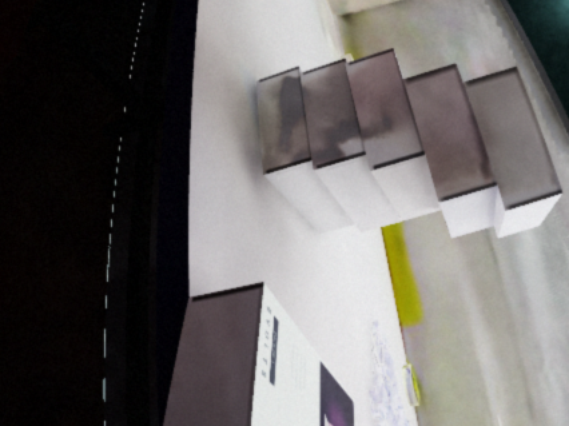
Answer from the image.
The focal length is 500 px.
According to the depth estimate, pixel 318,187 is 50.3 cm from the camera.
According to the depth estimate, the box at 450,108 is 40.2 cm from the camera.
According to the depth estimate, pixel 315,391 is 30.6 cm from the camera.
